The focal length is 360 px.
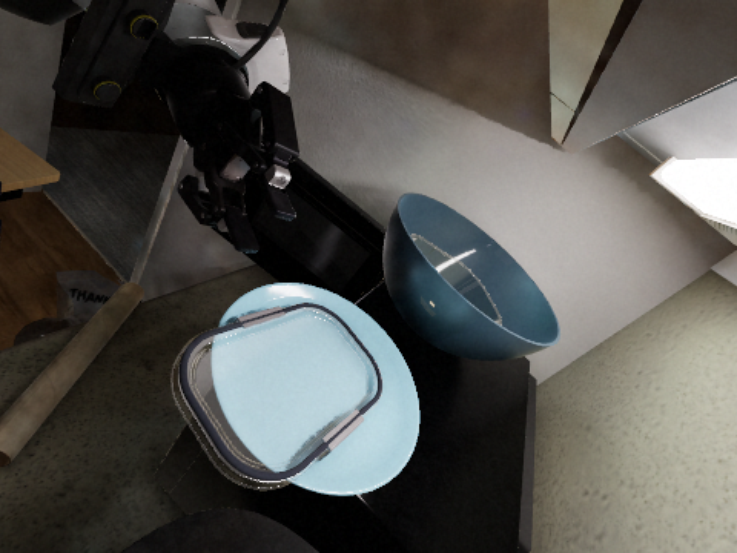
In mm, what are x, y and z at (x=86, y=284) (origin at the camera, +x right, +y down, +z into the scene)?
(-937, 27, 1222)

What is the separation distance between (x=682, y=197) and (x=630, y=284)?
8.72 inches

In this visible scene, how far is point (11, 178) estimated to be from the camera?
68.0 centimetres

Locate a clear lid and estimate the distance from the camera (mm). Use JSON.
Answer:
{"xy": [312, 397], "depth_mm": 321}

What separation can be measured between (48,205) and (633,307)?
223.2cm

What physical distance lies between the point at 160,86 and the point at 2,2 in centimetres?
11.5

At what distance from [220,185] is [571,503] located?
51.4 cm

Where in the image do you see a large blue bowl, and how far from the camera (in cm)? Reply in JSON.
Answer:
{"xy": [475, 337], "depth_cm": 41.3}

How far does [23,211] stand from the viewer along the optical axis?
1592 mm

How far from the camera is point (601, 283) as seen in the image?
0.627 m

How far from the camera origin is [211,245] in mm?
1043

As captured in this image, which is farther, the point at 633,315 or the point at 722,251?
the point at 633,315

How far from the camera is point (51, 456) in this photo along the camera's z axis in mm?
428

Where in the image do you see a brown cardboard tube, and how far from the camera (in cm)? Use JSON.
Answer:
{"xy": [23, 421], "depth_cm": 40.2}

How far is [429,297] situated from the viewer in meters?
0.415

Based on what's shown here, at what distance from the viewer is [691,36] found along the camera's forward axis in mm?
59

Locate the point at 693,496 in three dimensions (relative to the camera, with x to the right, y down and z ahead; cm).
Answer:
(28.8, 19.4, 31.1)

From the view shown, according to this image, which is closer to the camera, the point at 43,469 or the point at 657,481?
the point at 657,481

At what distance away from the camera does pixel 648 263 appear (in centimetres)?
58.7

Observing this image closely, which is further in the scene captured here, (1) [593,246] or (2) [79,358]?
(1) [593,246]
